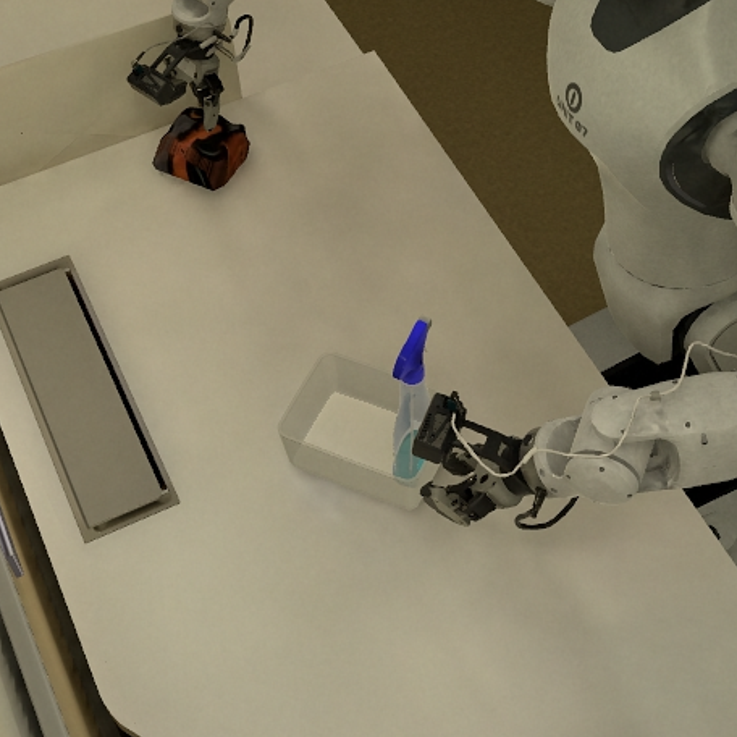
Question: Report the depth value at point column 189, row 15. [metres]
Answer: 2.17 metres.

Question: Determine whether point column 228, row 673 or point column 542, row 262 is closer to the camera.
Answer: Closer: point column 228, row 673

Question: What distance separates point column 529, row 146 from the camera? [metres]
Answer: The camera is 3.40 metres from point column 529, row 146.

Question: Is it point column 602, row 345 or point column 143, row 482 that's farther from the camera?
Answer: Point column 602, row 345 is the more distant one.

